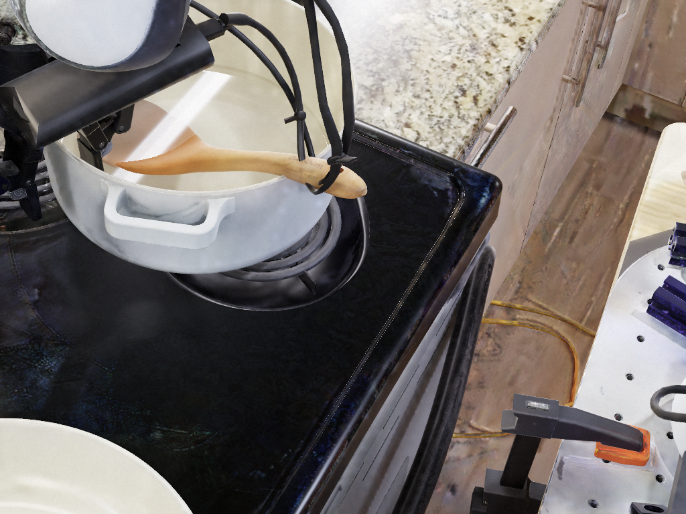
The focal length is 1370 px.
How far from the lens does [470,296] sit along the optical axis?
115.8cm

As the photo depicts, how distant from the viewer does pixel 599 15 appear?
1.742 meters

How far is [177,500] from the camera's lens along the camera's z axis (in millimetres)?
858

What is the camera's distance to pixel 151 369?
39.37 inches

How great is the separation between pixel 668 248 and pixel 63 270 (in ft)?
1.611

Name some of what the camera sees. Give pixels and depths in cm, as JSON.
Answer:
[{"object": "wooden utensil", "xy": [189, 152], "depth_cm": 107.4}, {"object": "drawer", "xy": [511, 114], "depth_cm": 140.7}]

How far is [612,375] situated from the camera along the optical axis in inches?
41.26

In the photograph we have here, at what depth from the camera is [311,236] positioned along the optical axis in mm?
1139

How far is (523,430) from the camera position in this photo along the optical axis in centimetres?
99.5

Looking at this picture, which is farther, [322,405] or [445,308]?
[445,308]

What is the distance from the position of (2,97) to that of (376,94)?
53.4cm

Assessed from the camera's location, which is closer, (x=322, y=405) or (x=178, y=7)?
(x=178, y=7)

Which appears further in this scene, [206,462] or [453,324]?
[453,324]

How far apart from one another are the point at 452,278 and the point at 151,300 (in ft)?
0.789

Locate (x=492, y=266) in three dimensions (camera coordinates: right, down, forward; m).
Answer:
(0.129, 0.008, 1.189)

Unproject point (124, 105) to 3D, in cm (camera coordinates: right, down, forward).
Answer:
(-13.5, -9.4, 84.8)

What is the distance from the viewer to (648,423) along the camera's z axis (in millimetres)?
1022

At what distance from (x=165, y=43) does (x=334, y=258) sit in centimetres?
40.8
